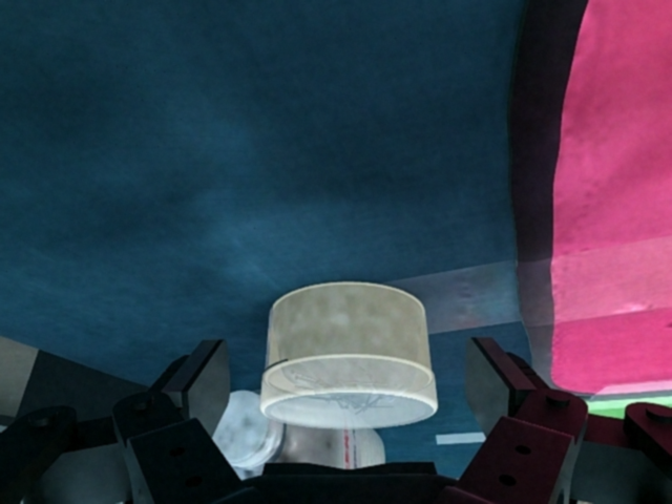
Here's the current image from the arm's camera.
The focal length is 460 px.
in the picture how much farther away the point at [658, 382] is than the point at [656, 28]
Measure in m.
~0.164 metres

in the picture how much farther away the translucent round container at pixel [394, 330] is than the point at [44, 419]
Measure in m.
~0.050 metres

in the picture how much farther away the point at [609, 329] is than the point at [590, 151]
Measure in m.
~0.083 metres

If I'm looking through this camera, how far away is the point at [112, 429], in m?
~0.101 metres

